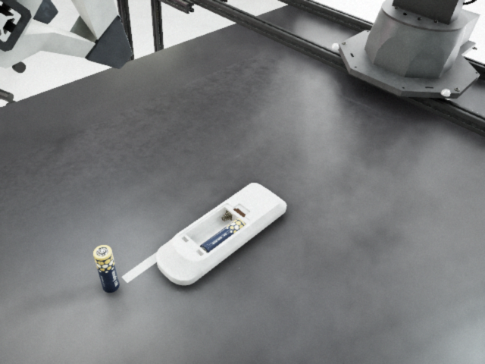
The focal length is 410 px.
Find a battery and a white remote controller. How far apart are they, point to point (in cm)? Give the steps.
Battery: pixel (107, 283), depth ≈ 34.3 cm
White remote controller: pixel (259, 212), depth ≈ 41.0 cm
Gap across the image ≈ 14.1 cm
Depth gap = 41.0 − 34.3 = 6.7 cm
Distance = √(gap across the image² + depth gap²) = √(14.1² + 6.7²) = 15.6 cm
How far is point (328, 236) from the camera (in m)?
0.420
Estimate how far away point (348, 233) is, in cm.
42.5
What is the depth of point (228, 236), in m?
0.388
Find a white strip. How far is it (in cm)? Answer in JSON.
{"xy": [136, 269], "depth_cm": 37.3}
